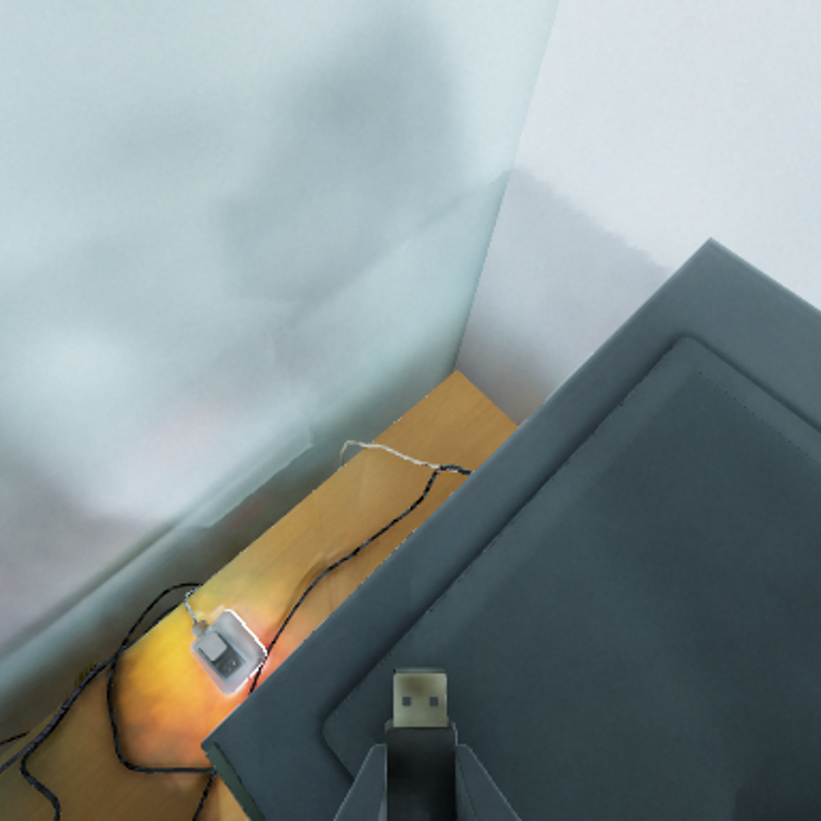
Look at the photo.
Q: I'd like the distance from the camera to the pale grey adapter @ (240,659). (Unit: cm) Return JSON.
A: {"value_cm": 44.0}
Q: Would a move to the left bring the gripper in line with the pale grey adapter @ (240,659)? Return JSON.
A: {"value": true}
